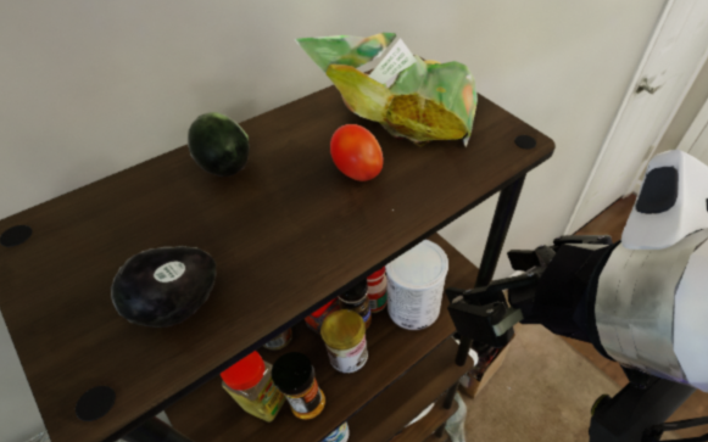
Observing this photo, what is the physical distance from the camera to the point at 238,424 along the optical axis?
665 millimetres

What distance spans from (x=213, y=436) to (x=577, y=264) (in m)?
0.623

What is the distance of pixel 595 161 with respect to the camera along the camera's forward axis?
69.28 inches

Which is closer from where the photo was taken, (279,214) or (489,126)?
(279,214)

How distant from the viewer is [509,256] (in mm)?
409

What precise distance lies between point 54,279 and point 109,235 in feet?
0.206

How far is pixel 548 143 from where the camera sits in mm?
539

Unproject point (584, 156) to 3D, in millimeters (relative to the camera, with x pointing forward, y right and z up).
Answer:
(1669, 958, 258)

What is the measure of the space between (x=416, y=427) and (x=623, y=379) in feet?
3.533

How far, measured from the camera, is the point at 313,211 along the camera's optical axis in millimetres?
484

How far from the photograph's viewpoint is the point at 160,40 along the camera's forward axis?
61.5 centimetres

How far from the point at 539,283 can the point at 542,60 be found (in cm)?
103.4

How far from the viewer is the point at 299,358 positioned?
1.927 ft

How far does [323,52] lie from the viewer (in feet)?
1.821

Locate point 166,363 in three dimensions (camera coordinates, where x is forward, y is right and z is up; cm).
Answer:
(37.2, -15.6, -12.5)

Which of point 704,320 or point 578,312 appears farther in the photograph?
point 578,312

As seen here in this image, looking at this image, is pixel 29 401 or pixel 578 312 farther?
pixel 29 401
